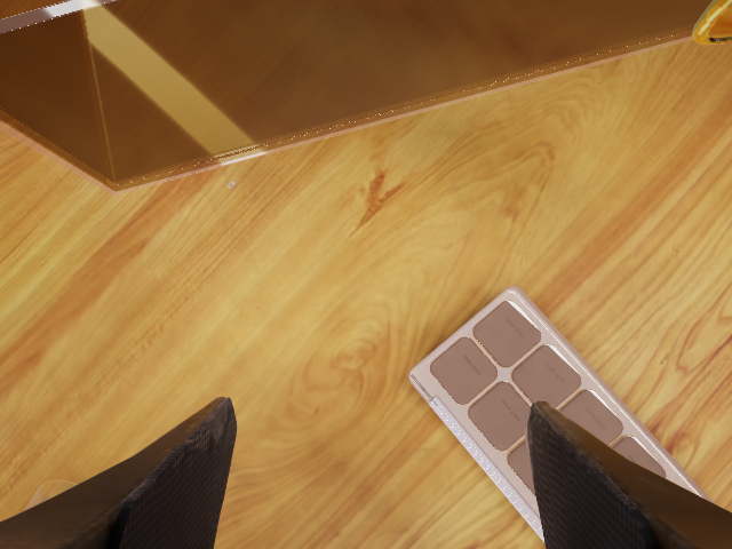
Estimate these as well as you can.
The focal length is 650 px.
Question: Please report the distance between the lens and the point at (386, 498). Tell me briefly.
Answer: Roughly 24.2 cm from the viewpoint.

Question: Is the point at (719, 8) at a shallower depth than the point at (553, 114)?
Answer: Yes

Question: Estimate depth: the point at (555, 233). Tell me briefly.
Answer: Around 25.2 cm.

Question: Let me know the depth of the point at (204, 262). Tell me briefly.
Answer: I'd say 26.3 cm.

